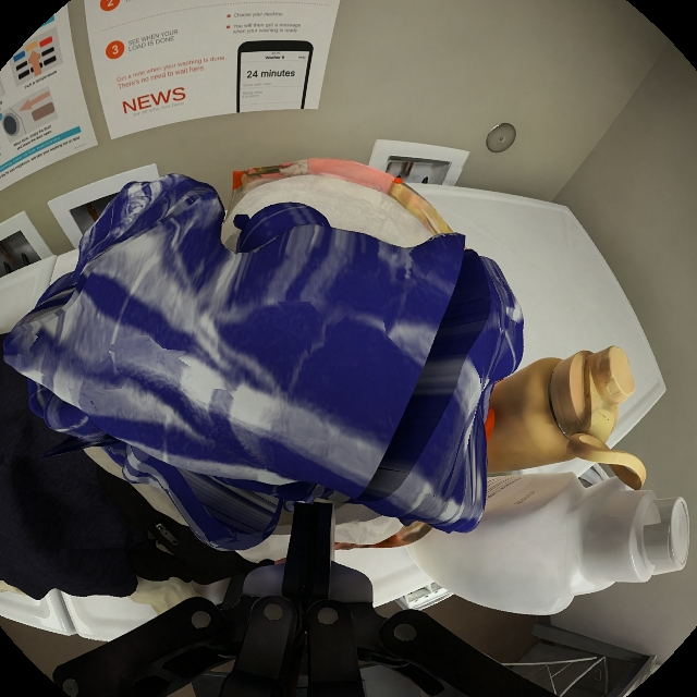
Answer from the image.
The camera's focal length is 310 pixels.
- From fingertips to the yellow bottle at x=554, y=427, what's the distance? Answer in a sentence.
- Distance is 0.184 m.
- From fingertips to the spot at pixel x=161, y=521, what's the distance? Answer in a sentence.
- Distance is 0.181 m.
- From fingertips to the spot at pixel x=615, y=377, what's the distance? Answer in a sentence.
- Distance is 0.201 m.
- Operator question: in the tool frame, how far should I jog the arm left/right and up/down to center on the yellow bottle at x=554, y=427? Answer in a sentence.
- Go 0.164 m to the right and 0.027 m down.
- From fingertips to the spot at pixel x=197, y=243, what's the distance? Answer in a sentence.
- Distance is 0.102 m.
